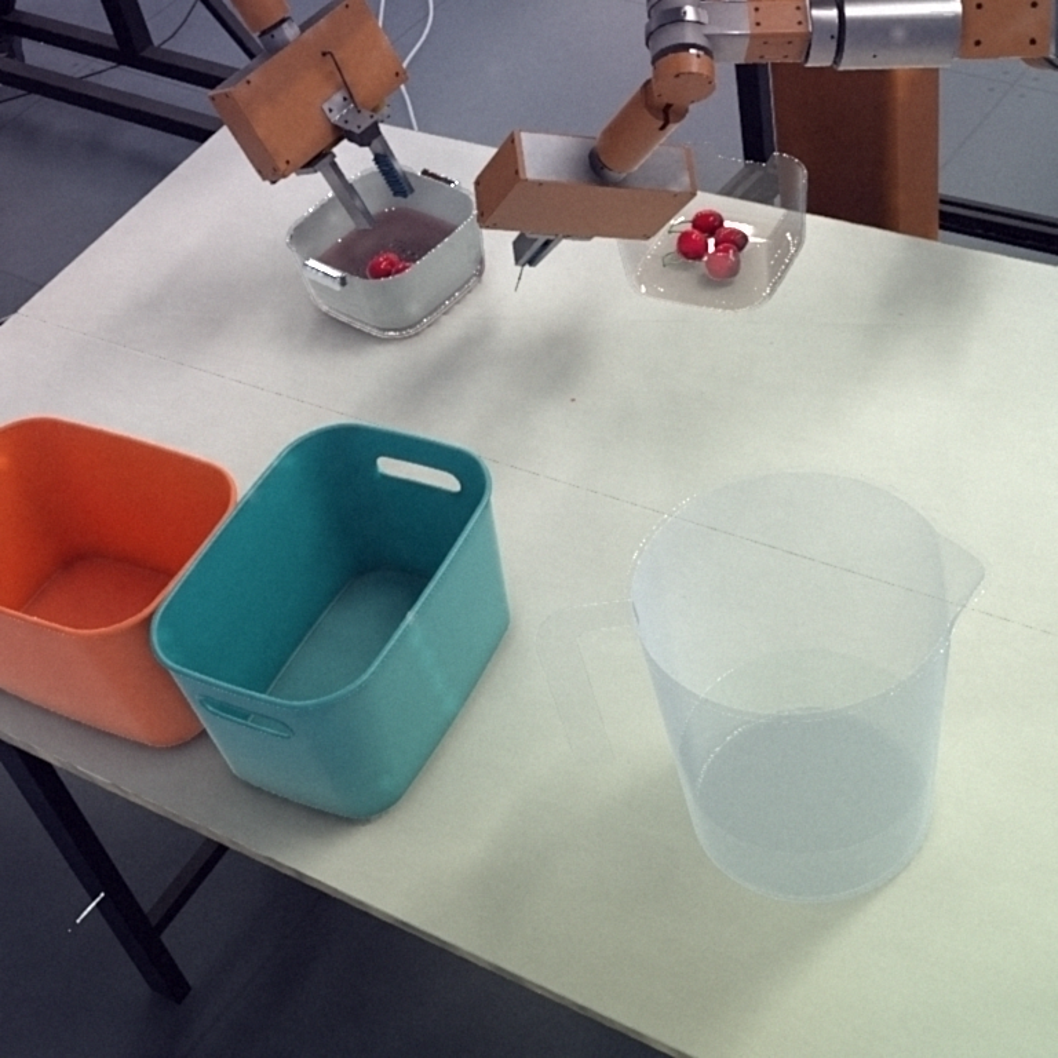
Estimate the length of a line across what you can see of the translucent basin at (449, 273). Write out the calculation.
Actual size ≈ 17.4 cm
Endpoints: (293, 258), (482, 275)
Size in pixels = √((482 − 293)² + (275 − 258)²) = 190 px
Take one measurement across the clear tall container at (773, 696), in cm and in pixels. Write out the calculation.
Actual size ≈ 23.3 cm
Endpoints: (685, 797), (907, 494)
Size in pixels = √((907 − 685)² + (797 − 494)²) = 376 px
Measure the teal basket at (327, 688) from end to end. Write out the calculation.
Actual size ≈ 28.3 cm
Endpoints: (232, 770), (457, 446)
Size in pixels = √((457 − 232)² + (770 − 446)²) = 394 px
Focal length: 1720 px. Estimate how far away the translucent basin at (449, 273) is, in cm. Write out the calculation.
Depth = focal length × actual size / size in pixels = 1720 × 17.4 / 190 = 157.5 cm
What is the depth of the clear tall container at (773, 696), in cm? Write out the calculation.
Depth = focal length × actual size / size in pixels = 1720 × 23.3 / 376 = 106.6 cm
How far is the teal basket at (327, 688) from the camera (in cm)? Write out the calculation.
Depth = focal length × actual size / size in pixels = 1720 × 28.3 / 394 = 123.5 cm
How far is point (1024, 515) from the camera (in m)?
1.307
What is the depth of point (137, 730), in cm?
128.1
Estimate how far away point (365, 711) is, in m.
1.132
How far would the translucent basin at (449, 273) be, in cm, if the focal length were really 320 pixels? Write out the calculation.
Depth = focal length × actual size / size in pixels = 320 × 17.4 / 190 = 29.3 cm
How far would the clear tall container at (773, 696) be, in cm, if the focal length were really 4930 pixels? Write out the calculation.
Depth = focal length × actual size / size in pixels = 4930 × 23.3 / 376 = 305.5 cm
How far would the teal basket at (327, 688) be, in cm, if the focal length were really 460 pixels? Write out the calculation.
Depth = focal length × actual size / size in pixels = 460 × 28.3 / 394 = 33.0 cm
